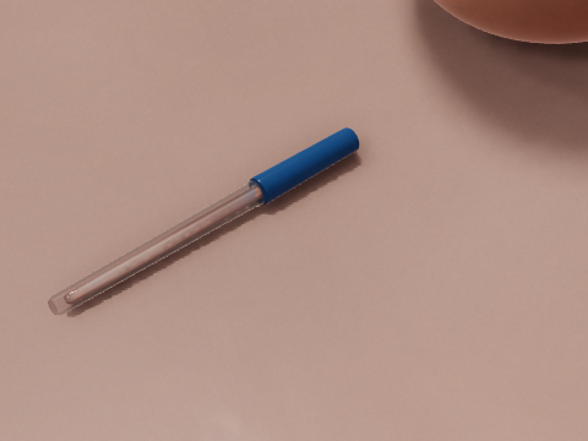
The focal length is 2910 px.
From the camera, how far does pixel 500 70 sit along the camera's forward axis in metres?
1.010

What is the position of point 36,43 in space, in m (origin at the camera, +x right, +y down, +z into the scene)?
(-0.091, -0.062, 1.026)

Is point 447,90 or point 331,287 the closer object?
point 331,287

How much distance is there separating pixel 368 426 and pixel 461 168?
0.124m

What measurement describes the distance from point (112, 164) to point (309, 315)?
99 millimetres

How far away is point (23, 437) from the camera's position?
2.892 feet

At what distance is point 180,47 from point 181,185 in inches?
2.92

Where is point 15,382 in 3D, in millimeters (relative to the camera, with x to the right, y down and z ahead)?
(-86, 50, 899)

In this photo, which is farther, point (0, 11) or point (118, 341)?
point (0, 11)

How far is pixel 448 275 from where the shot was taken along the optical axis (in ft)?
3.060

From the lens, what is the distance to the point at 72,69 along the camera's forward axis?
1.014 meters

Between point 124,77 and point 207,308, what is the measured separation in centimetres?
12.1

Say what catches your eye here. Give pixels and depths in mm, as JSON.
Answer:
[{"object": "thermometer", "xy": [259, 192], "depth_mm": 952}]

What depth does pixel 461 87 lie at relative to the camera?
1.003 m

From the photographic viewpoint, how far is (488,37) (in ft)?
3.359

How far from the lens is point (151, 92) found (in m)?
1.004

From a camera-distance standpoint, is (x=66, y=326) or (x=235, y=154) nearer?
(x=66, y=326)

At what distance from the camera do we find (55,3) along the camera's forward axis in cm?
104.3
